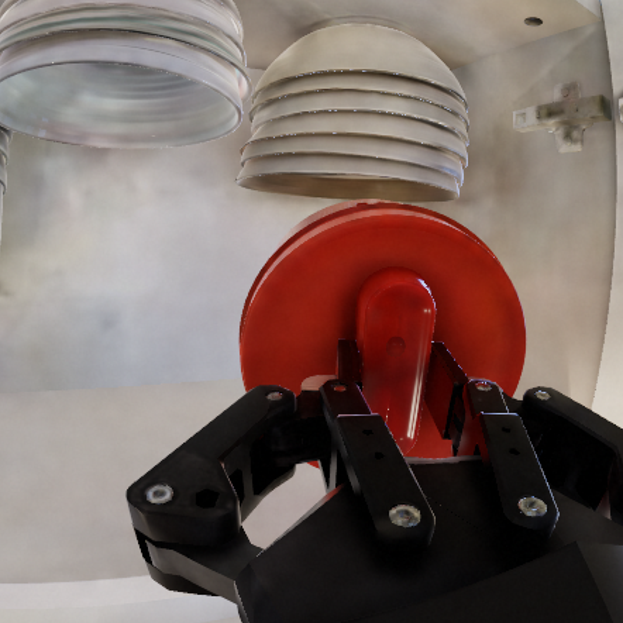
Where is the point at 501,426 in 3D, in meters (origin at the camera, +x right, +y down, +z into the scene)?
(0.046, 0.027, 0.097)

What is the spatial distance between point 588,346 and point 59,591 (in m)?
0.355

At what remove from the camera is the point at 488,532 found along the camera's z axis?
0.237 ft

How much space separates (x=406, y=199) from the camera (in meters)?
0.418

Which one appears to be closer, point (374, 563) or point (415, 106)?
point (374, 563)

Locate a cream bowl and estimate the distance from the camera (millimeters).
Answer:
(436, 162), 279 millimeters

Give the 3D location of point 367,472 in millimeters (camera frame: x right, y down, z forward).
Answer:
(11, 31, 82)

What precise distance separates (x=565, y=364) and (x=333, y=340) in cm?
22.3

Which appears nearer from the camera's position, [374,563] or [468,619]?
[468,619]

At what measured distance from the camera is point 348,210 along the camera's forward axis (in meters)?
0.165

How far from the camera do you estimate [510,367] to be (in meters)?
0.171

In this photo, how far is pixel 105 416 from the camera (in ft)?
1.109

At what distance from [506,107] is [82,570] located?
438 millimetres

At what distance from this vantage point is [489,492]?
8.4 cm

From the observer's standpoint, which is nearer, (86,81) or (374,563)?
(374,563)

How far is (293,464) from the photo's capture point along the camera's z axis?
12.1 centimetres

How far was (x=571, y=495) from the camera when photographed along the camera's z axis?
10.4 centimetres

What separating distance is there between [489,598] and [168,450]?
0.947 ft
